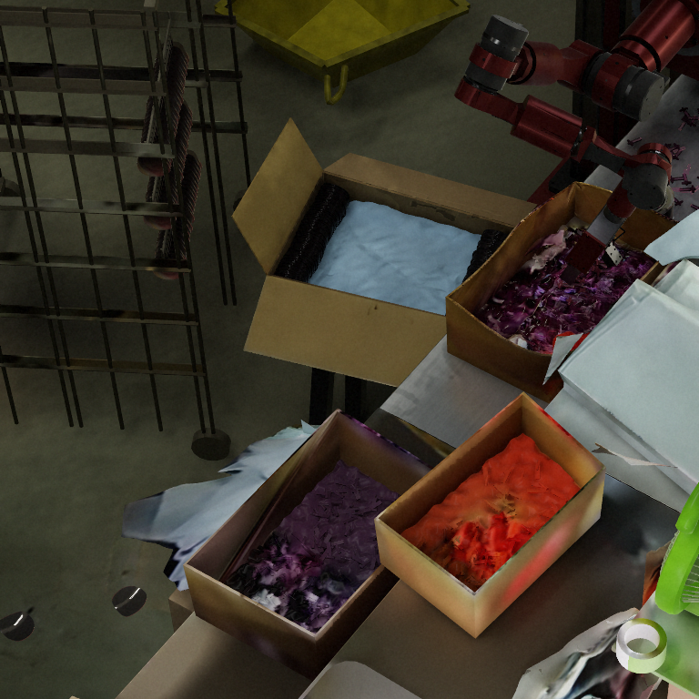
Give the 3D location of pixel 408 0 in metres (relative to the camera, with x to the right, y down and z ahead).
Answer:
(0.139, -0.824, 5.771)

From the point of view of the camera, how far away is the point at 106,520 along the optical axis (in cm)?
494.1

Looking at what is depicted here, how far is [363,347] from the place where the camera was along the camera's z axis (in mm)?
4371

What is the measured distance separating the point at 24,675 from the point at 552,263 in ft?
4.387

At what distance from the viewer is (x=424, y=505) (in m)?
3.716

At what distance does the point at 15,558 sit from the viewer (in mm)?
4890

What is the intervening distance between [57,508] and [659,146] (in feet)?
5.376

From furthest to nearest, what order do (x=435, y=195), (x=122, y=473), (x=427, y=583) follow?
(x=122, y=473) → (x=435, y=195) → (x=427, y=583)

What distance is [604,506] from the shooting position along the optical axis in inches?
148.32

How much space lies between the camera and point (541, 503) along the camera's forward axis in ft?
12.222

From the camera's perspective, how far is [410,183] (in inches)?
181.44

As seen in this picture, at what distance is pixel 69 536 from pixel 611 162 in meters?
1.563

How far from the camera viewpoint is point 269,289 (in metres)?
4.435

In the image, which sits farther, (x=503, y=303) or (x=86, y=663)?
(x=86, y=663)

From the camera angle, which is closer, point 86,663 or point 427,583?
point 427,583

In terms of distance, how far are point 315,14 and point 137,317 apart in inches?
55.89

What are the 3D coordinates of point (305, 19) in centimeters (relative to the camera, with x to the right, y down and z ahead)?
(-10.6, -79.1, 585.6)
